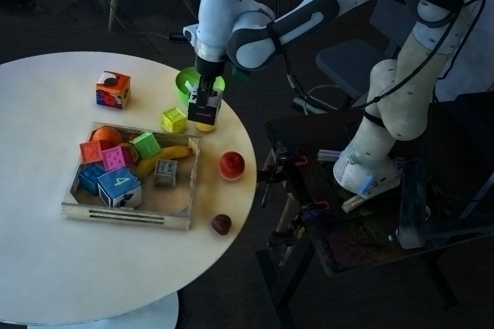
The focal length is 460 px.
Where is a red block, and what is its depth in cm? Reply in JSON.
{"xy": [89, 155], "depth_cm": 118.0}
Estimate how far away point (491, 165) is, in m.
1.71
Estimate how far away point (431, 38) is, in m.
1.04
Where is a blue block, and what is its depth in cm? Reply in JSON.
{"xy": [120, 183], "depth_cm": 113.4}
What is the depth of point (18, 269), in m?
1.02
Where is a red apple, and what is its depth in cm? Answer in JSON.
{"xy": [234, 165], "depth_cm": 127.6}
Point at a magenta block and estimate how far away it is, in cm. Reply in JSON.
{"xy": [124, 156], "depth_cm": 118.1}
